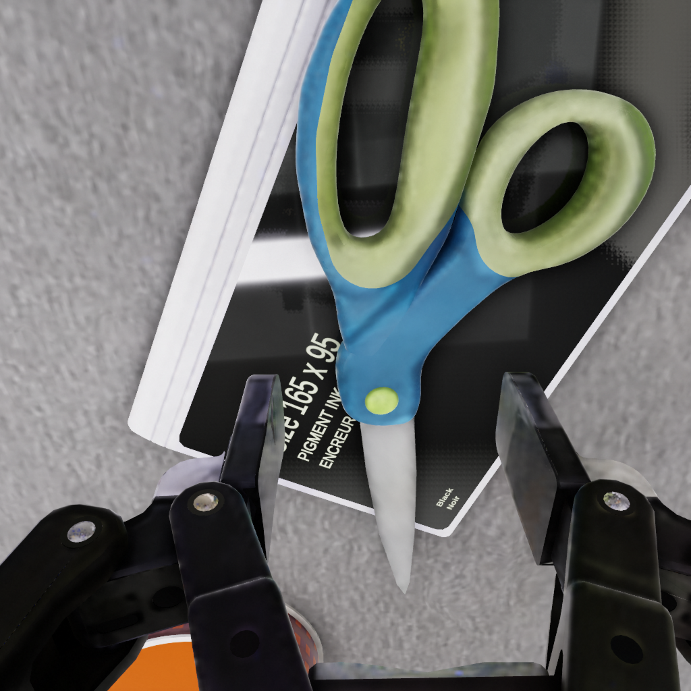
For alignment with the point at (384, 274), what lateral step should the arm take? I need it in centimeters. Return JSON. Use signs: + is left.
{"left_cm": 0.1}
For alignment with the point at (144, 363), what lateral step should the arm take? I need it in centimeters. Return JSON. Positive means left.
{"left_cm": 7.9}
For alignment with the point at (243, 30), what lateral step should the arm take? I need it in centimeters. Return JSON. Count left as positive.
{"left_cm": 3.7}
